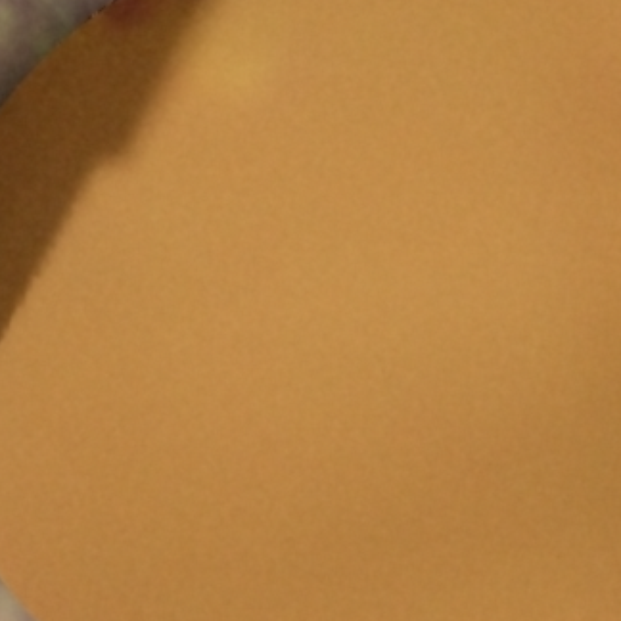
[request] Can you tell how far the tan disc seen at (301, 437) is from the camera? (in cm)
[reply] 7.2
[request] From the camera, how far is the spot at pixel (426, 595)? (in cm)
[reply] 7.6
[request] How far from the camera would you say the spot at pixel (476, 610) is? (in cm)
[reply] 7.6
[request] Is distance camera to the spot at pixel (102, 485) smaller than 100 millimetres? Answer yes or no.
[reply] Yes.
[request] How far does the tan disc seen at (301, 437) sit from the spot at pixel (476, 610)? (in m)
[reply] 0.017
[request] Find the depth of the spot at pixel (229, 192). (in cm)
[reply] 6.5
